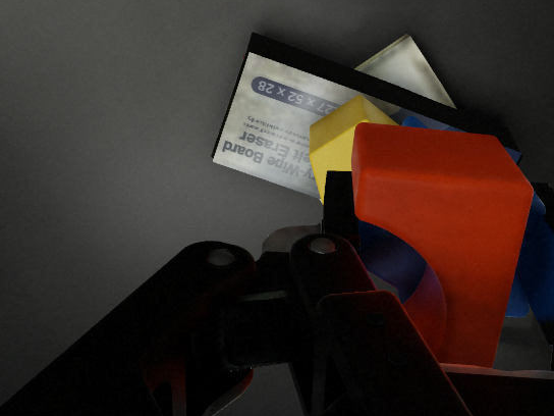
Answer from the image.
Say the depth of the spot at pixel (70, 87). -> 33.5 cm.
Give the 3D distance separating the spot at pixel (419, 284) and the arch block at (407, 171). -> 4.6 cm.
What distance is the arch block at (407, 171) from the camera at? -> 11.7 cm.
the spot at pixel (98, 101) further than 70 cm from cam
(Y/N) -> N.
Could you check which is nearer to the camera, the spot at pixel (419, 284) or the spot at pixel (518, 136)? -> The spot at pixel (419, 284).
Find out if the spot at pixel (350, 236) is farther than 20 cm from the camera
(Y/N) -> N.
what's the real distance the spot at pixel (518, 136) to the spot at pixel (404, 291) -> 20.3 cm.
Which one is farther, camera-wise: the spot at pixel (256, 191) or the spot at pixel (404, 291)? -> The spot at pixel (256, 191).
